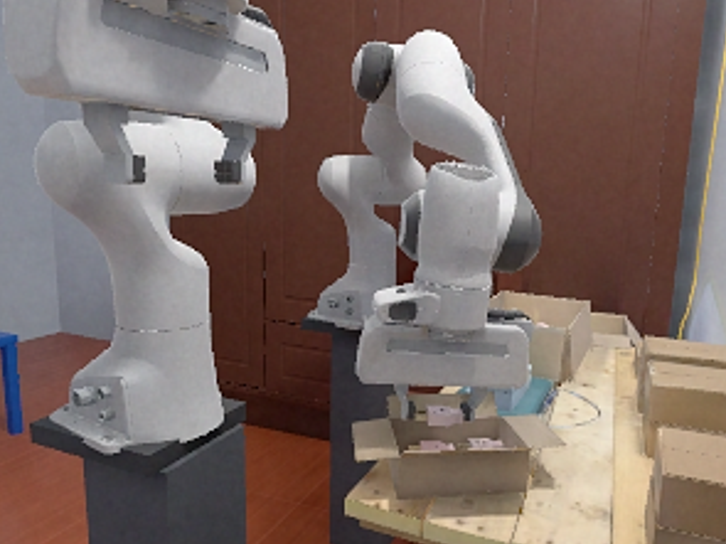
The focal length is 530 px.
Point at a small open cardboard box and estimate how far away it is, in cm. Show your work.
Position in the image: (498, 464)
Edges: (354, 450), (561, 440)
Size in the image = √((561 − 354)² + (450 − 440)²) = 207 px
Actual size ≈ 24.4 cm
Depth = focal length × actual size / size in the image = 530 × 24.4 / 207 = 62.5 cm
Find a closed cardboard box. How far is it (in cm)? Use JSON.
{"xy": [690, 402], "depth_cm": 67.8}
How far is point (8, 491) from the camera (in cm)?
155.2
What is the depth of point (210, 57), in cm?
36.1
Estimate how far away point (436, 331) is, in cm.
58.9
